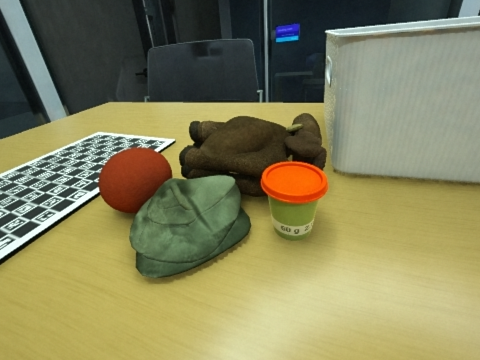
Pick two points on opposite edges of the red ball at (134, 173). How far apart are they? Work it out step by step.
Actual size ≈ 7.4 cm
Opposite edges: (106, 202), (157, 152)
Size in the image = √((157 - 106)² + (202 - 152)²) = 71 px
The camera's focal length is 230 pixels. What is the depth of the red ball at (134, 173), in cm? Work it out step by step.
Distance from the camera = focal length × actual size / size in the image = 230 × 7.4 / 71 = 24.0 cm
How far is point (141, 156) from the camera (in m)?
0.25
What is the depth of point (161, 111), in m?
0.67
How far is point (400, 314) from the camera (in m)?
0.15
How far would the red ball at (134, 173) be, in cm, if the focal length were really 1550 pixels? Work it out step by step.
Distance from the camera = focal length × actual size / size in the image = 1550 × 7.4 / 71 = 161.5 cm
